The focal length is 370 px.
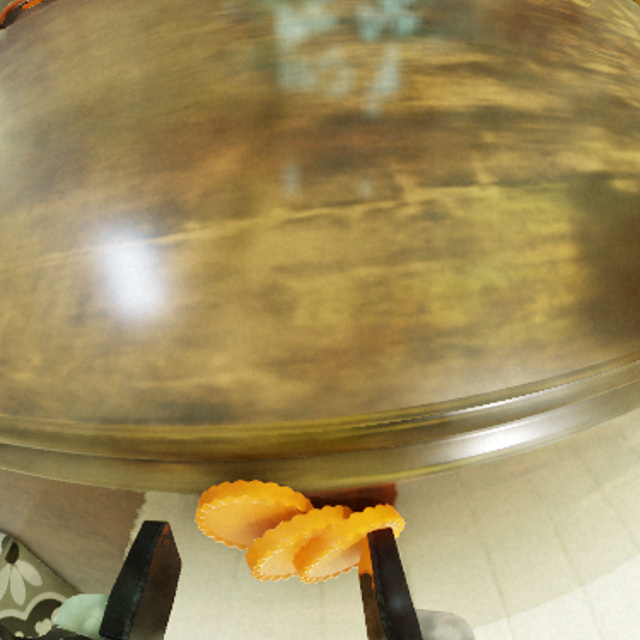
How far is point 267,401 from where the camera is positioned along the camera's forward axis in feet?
0.279

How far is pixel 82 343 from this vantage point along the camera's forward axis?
9.0 cm

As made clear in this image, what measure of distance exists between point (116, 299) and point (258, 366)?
0.045 m

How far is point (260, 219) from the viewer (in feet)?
0.322

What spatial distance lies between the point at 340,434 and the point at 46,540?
5.95 inches

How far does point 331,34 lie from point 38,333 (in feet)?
0.520

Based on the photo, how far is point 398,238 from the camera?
95 mm

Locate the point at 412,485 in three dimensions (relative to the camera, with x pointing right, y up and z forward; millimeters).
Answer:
(25, -45, 92)

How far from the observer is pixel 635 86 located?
0.117 metres

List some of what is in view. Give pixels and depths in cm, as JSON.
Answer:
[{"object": "orange disc", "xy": [337, 540], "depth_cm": 7.8}]

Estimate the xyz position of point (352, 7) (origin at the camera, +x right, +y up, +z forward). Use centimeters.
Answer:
(1.8, 14.5, 13.0)

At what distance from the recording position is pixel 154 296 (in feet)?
0.305

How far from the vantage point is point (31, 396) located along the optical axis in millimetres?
86

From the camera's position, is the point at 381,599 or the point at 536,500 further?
the point at 536,500

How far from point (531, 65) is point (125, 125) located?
0.173m

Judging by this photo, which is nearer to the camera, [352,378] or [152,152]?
[352,378]

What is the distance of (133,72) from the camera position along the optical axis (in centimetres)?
12.3

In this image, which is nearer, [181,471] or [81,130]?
[181,471]
